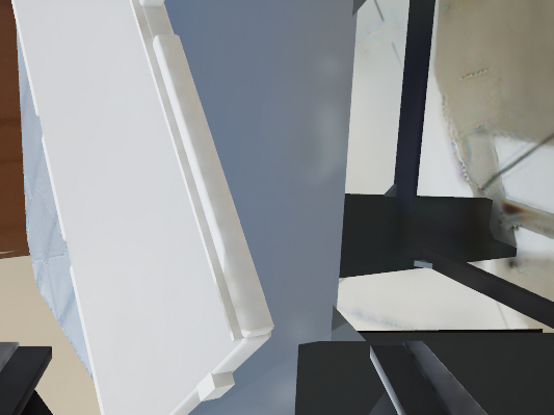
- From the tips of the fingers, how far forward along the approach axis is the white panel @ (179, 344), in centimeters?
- ~5.8 cm
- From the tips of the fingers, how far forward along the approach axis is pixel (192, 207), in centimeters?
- ~3.9 cm
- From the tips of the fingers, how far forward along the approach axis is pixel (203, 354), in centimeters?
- ~4.0 cm
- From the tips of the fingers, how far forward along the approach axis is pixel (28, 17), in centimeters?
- ~24.8 cm
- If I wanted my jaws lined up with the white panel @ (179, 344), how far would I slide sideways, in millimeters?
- left by 11 mm
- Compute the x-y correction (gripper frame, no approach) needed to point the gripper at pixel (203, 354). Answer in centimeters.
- left by 0.3 cm and down by 1.2 cm
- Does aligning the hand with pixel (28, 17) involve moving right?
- no
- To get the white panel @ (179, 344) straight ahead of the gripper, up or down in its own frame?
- down
